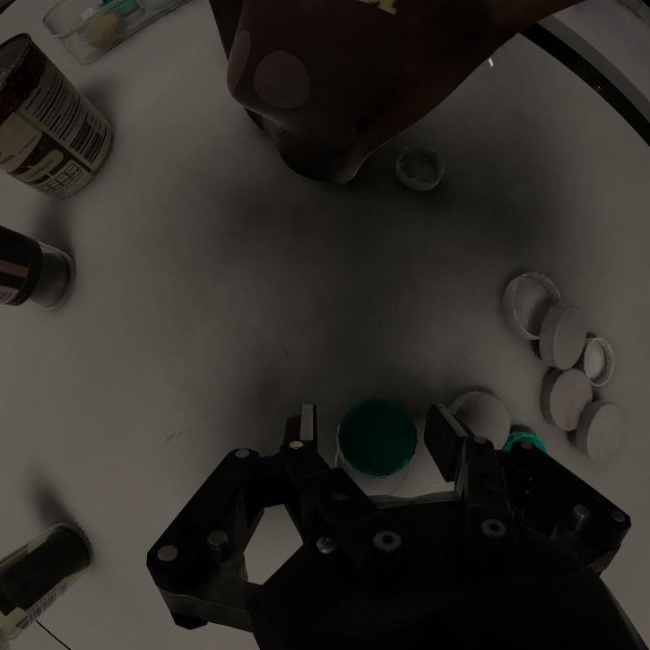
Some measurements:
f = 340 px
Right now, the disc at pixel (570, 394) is thirteen centimetres from the gripper tips.
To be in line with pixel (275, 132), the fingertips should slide five centimetres left.
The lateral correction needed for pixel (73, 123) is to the left.
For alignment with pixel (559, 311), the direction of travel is right.
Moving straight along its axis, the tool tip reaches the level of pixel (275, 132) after four centimetres.
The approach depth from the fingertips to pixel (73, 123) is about two centimetres.
